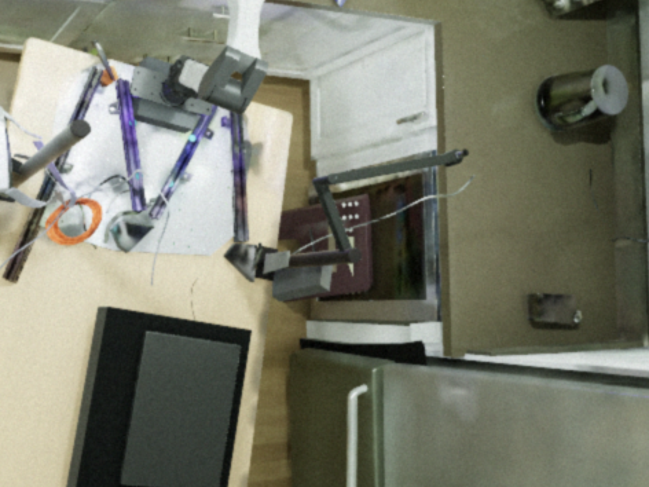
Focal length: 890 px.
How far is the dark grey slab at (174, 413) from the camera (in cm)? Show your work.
True size ≈ 23.9 cm
Edges: (130, 407), (229, 422)
Apparent size = √((229 − 130)² + (422 − 407)²) = 100 px
Distance from the camera = focal length × true size / apparent size = 890 × 23.9 / 100 = 212.7 cm
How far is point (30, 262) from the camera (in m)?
1.992
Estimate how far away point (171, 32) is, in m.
2.540
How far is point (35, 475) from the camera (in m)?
1.974
